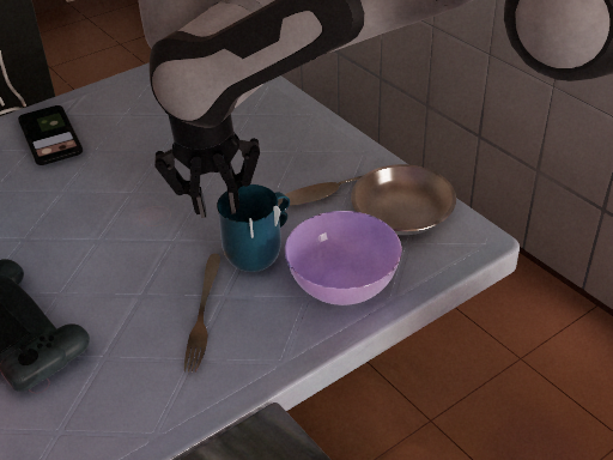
The metal spoon at (x=327, y=191) is how far from the camera in cm? A rough figure will do.
Answer:
Roughly 127 centimetres from the viewpoint.
The phone at (x=41, y=125) is how far from the camera in cm? A rough figure will do.
Answer:
Roughly 142 centimetres from the viewpoint.
The metal fork at (x=214, y=261) is how far from the camera in cm? A rough figure will do.
Answer:
Roughly 116 centimetres from the viewpoint.
The small metal dish at (x=419, y=207) is how far from the camera in cm? A rough figure will do.
Answer:
Roughly 123 centimetres from the viewpoint.
The purple bowl at (x=360, y=246) is how far from the camera in cm? A rough figure will do.
Answer:
Roughly 114 centimetres from the viewpoint.
The dark teal mug at (x=256, y=210) is how far from the camera in cm? A rough figure will do.
Answer:
Roughly 116 centimetres from the viewpoint.
